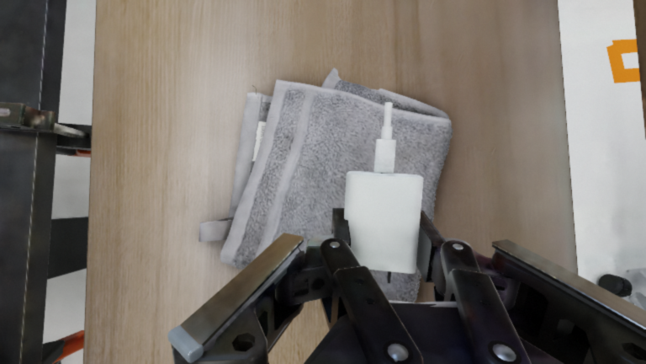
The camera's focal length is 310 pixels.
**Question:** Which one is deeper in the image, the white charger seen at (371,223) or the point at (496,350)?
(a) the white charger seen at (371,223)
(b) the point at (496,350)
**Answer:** a

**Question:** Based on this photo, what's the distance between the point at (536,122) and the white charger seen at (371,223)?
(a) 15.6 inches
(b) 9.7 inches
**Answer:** b

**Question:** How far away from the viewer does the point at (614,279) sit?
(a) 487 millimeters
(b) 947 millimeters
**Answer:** b

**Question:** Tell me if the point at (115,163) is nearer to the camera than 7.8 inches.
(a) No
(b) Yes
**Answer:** a

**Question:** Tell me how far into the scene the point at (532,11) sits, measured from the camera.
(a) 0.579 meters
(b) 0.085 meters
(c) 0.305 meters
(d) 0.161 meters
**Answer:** c

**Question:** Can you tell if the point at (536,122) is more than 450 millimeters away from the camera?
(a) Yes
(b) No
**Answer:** b

